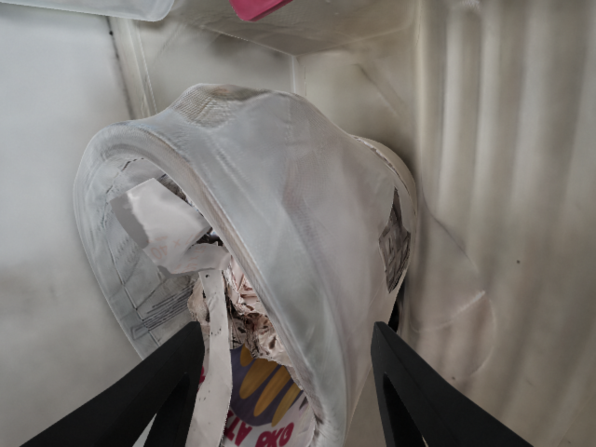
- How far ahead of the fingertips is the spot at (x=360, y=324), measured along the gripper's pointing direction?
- 0.048 metres forward.
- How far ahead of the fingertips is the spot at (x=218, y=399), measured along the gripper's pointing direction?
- 0.079 metres forward.
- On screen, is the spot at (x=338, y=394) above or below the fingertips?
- Below.
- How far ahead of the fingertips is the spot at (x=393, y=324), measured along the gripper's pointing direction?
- 0.231 metres forward.
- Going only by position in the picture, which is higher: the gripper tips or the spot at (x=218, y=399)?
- The gripper tips.
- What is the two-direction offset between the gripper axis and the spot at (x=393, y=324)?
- 0.132 metres right, 0.232 metres down.
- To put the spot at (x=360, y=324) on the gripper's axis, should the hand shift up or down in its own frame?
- Down.
